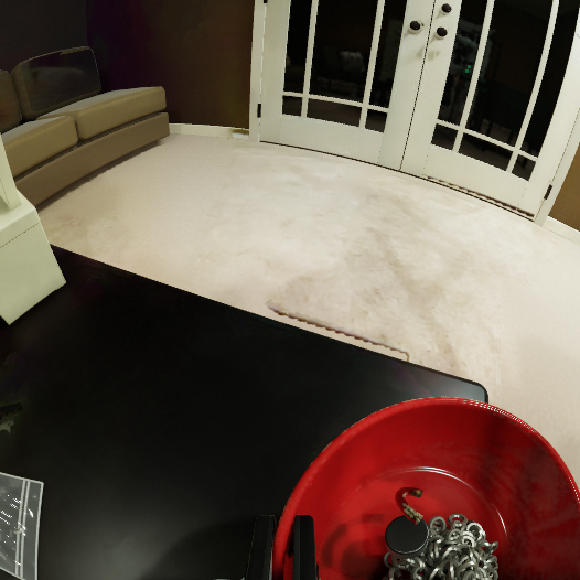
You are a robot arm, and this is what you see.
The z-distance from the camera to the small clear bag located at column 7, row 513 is 109 mm.
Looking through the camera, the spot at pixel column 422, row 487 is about 118 mm away.
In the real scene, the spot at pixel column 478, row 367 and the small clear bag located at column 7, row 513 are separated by 972 mm, point to point.
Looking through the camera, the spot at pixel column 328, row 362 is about 233 mm away.
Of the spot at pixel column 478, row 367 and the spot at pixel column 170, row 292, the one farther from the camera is the spot at pixel column 478, row 367.
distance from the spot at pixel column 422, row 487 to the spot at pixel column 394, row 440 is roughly 31 mm
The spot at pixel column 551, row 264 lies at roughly 1237 mm from the camera.
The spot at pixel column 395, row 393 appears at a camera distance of 214 mm.
